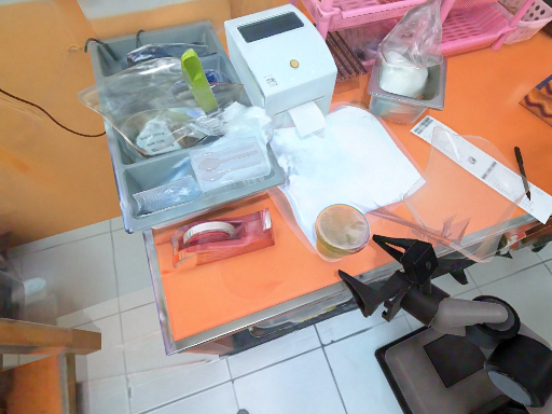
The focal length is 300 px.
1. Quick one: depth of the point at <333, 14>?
61.6 cm
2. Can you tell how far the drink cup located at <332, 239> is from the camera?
49.8 cm
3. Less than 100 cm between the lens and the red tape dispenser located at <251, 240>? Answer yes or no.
yes
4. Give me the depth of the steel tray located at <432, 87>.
70.2 cm
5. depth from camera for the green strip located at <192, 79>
47.7 cm
